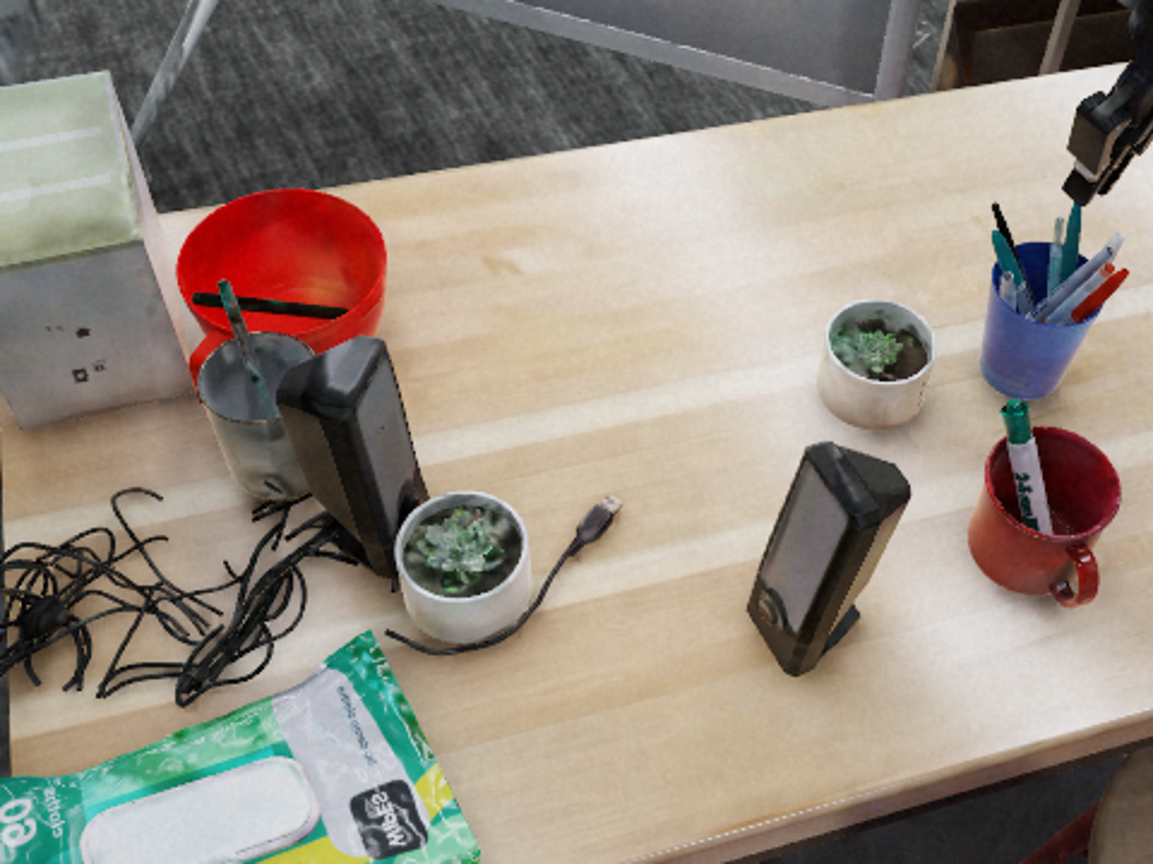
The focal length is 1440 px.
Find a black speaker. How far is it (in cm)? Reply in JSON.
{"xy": [829, 500], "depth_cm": 80.0}
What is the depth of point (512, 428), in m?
1.006
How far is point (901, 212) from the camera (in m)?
1.168
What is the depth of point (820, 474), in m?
0.803
